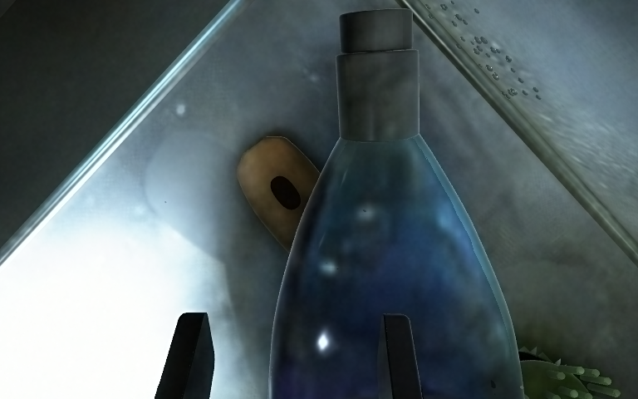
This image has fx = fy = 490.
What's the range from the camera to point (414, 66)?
Approximately 0.179 m.
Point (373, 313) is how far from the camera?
Approximately 0.187 m.
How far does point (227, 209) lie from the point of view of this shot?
Approximately 0.245 m.
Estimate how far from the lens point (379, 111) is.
Approximately 0.177 m.
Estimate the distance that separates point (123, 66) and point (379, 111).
Approximately 0.093 m.
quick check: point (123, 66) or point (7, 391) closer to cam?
Point (123, 66).
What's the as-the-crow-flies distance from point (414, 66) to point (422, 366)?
Approximately 0.112 m.
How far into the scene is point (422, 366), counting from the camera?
Approximately 0.189 m.
